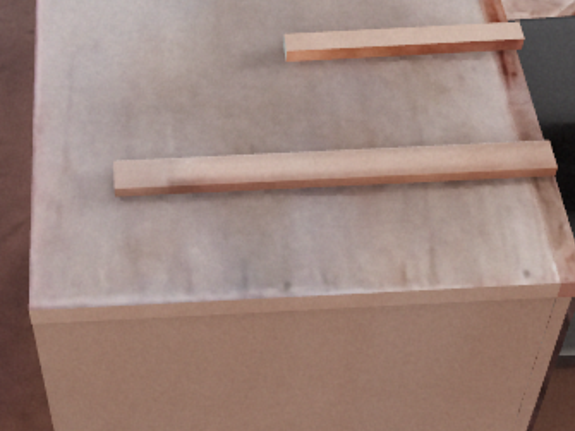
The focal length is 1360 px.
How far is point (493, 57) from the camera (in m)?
1.073
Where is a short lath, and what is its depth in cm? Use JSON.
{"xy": [399, 47], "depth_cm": 106.9}
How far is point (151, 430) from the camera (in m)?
1.069
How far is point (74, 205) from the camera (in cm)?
98.8
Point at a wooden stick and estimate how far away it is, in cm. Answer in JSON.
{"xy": [193, 181], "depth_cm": 98.7}
